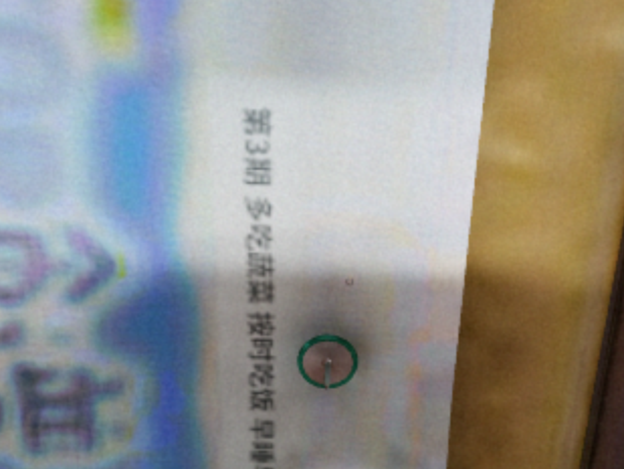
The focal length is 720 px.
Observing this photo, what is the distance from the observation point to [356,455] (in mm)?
138

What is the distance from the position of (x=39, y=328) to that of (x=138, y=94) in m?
0.048

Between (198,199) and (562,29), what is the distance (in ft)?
0.212

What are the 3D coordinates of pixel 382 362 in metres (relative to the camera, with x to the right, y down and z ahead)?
(0.013, 0.024, 0.132)

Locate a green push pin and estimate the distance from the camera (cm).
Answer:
(328, 352), 12.9 cm

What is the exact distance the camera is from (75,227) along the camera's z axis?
4.93 inches

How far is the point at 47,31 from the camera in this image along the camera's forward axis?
0.373ft

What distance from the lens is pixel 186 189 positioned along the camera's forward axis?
0.400 ft

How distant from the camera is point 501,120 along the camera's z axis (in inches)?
4.59

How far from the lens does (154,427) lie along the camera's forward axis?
0.454 feet

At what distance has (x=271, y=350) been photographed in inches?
5.23

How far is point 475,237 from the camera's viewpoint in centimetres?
12.4

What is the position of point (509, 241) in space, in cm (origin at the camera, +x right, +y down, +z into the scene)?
(3.5, 0.1, 12.4)

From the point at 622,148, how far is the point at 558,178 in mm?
11

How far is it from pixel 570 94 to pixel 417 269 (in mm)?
39

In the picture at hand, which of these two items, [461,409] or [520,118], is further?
[461,409]

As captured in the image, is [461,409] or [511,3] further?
[461,409]
